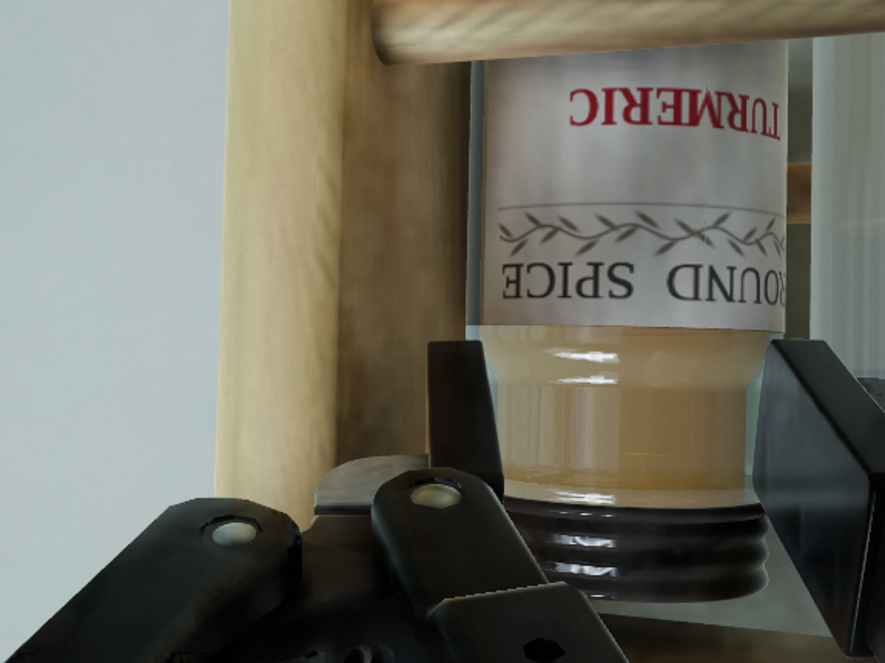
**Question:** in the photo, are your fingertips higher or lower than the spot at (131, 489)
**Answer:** higher

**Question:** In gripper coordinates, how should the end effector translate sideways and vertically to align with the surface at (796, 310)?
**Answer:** right: 42 mm; down: 10 mm

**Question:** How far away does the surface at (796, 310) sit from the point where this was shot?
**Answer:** approximately 226 mm

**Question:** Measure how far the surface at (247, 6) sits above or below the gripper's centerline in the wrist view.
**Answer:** up: 49 mm

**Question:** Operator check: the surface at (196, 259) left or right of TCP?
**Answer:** left

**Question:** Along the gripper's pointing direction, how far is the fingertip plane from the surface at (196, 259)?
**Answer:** approximately 106 mm

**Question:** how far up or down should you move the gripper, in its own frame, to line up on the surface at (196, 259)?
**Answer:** down: 18 mm

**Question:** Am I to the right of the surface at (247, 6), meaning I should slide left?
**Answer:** yes

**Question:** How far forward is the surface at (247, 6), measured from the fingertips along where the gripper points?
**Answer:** approximately 9 mm

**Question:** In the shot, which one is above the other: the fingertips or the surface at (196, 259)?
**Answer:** the surface at (196, 259)

